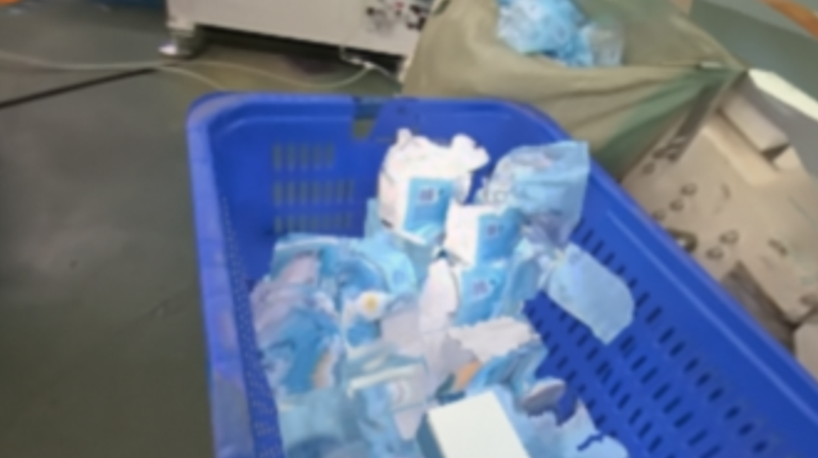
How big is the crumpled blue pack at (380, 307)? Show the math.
Actual size ≈ 13.7 cm
Opposite edges: (368, 240), (387, 344)
Apparent size = √((387 - 368)² + (344 - 240)²) = 106 px
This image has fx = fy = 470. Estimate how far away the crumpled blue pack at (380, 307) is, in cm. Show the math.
Distance from the camera = focal length × actual size / apparent size = 470 × 13.7 / 106 = 60.7 cm
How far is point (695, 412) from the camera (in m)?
0.526
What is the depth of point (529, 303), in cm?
75.5
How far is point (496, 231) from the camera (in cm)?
68.5
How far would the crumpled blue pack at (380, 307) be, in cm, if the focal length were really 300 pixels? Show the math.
Distance from the camera = focal length × actual size / apparent size = 300 × 13.7 / 106 = 38.8 cm
